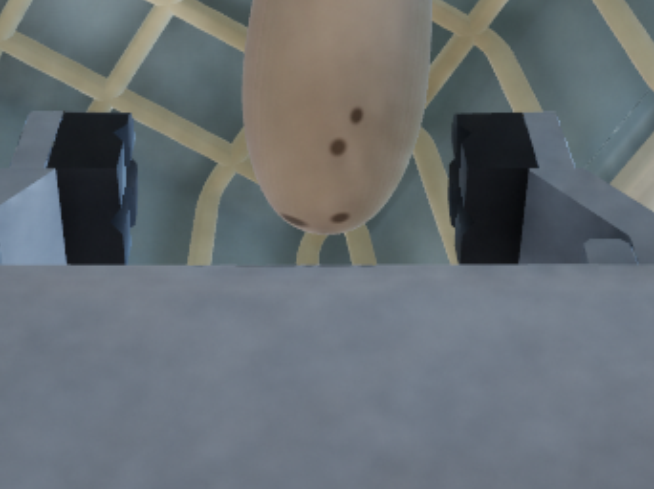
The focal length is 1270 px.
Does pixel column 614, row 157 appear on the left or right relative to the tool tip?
right

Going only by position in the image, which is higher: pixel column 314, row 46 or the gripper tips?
pixel column 314, row 46

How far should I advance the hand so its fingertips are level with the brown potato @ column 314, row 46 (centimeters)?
approximately 3.3 cm

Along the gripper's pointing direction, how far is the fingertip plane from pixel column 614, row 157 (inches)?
approximately 0.7 in

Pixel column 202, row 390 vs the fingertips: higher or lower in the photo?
lower

